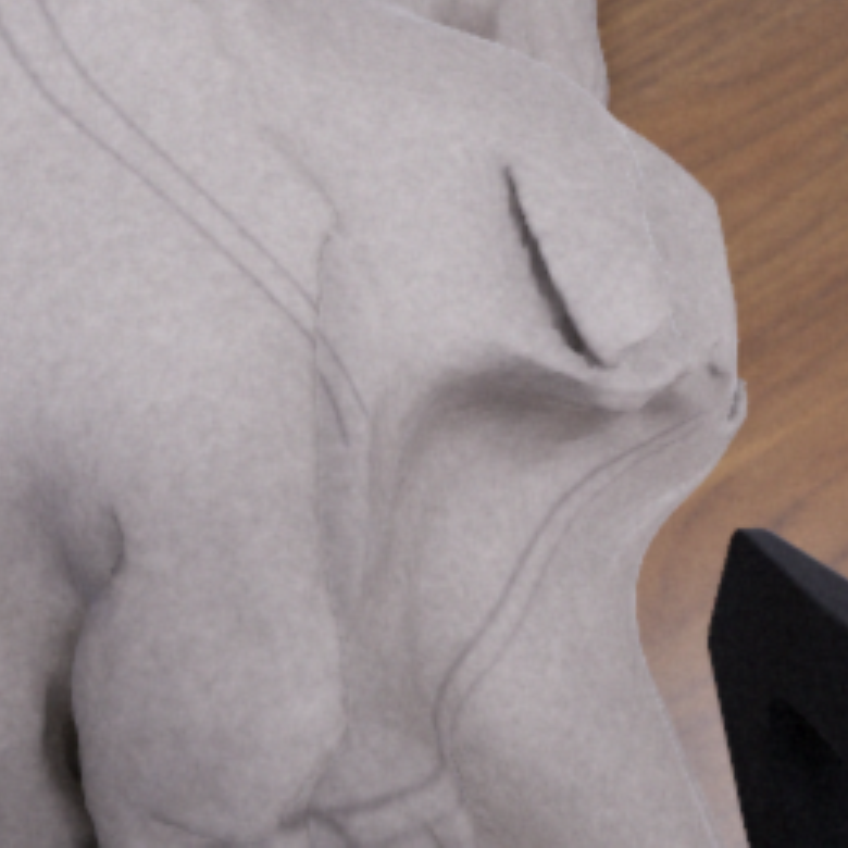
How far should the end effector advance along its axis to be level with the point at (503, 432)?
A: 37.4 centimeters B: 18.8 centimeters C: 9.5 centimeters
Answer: C
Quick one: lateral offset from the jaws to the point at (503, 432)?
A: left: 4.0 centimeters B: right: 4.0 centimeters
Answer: B
